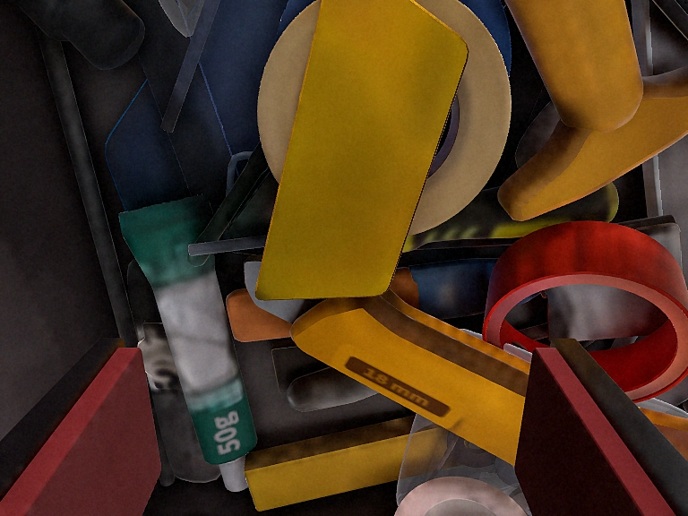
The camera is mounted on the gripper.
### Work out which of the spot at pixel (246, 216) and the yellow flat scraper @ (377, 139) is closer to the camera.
yellow flat scraper @ (377, 139)

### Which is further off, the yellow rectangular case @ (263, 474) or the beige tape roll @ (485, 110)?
yellow rectangular case

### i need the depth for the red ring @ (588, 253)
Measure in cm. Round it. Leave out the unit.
16

